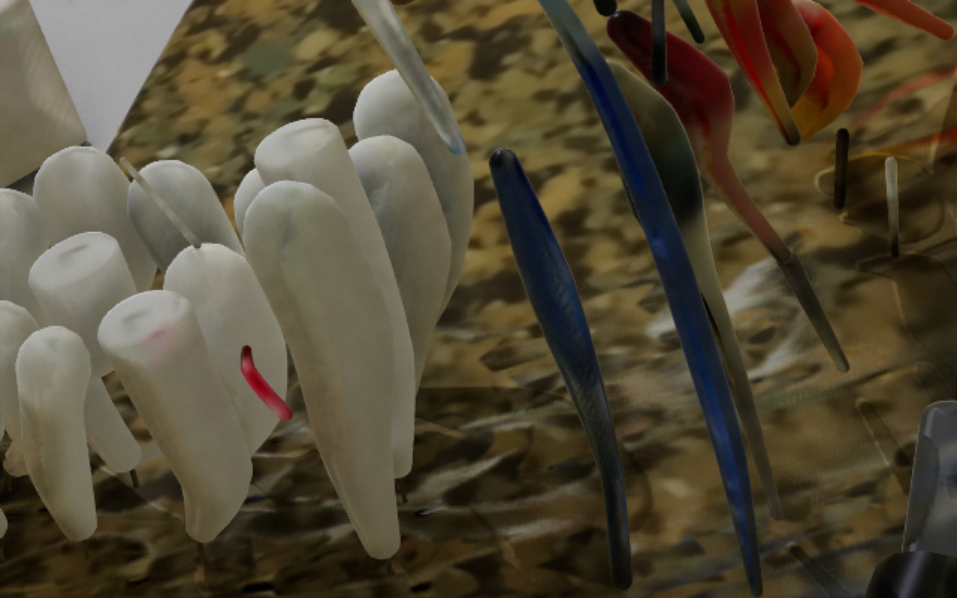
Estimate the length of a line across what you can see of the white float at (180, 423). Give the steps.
Actual size ≈ 1.6 cm
Edge pixels: (152, 436), (230, 400)
Apparent size = √((230 - 152)² + (436 - 400)²) = 86 px
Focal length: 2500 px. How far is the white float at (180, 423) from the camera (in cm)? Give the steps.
Depth = focal length · actual size / apparent size = 2500 · 1.6 / 86 = 46.5 cm
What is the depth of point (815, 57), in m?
0.52
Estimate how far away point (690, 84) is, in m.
0.44
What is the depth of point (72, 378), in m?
0.47
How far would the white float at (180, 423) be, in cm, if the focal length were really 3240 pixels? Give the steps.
Depth = focal length · actual size / apparent size = 3240 · 1.6 / 86 = 60.3 cm
